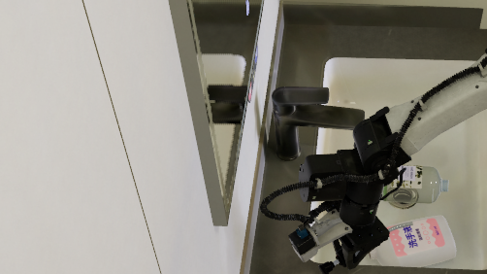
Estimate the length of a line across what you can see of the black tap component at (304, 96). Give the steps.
True size ≈ 10.2 cm
Endpoints: (271, 96), (329, 96)
Apparent size = 329 - 271 = 58 px
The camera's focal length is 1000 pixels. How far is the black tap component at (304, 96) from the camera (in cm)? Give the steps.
Distance from the camera = focal length × true size / apparent size = 1000 × 10.2 / 58 = 175.9 cm
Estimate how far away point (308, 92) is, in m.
1.768
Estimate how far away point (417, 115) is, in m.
1.416
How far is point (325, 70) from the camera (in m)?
2.031
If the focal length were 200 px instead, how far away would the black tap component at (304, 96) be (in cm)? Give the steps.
Distance from the camera = focal length × true size / apparent size = 200 × 10.2 / 58 = 35.2 cm
